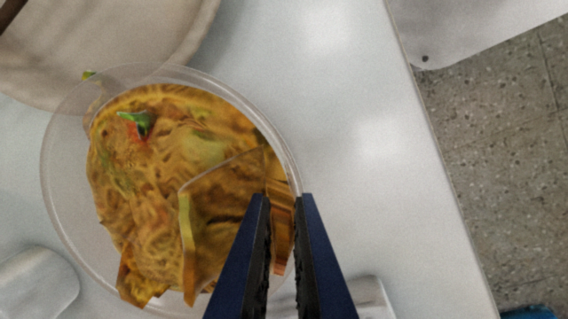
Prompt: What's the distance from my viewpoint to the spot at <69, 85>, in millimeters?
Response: about 165 millimeters

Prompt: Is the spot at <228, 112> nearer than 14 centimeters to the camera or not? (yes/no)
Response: yes

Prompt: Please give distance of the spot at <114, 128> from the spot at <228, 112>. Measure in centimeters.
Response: about 5 centimeters

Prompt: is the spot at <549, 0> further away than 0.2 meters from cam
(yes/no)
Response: yes

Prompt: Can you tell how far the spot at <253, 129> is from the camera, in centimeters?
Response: about 11 centimeters

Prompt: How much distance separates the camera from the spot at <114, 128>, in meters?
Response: about 0.12 meters

